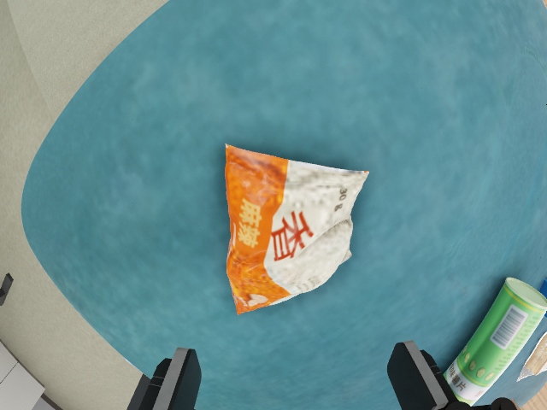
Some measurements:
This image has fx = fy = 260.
Operator: In this image, how far are the gripper's fingertips from the green chips can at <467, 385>?
Robot: 11.0 in
Operator: What's the straight-line gap from fingertip to the surface at <67, 286>?
Robot: 10.3 in
Operator: In the wrist cam view, is the surface at <467, 382> up or down from where the gripper points, and by how much?
Robot: 6.4 in down
Operator: What movement along the gripper's own three axes takes its tips to the surface at <298, 65>?
Robot: 0.3 in to the right, 5.5 in up, 3.9 in forward
Operator: Should the end effector go left or right so it's aligned with the surface at <467, 382>?
Robot: right
Operator: If the gripper moves 4 in in the direction it points, is it still short of the surface at <467, 382>, or not? True or false?
Robot: false
